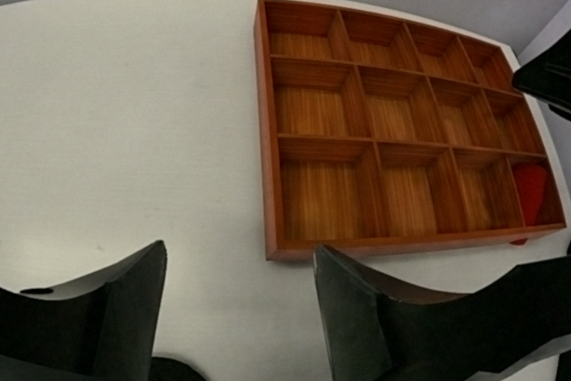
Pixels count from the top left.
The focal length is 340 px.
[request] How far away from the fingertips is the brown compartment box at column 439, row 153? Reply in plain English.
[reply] 24.1 centimeters away.
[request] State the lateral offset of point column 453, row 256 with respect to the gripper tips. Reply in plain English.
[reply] My estimate is 21.0 centimeters to the right.
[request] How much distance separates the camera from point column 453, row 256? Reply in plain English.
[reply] Estimated at 28.7 centimeters.
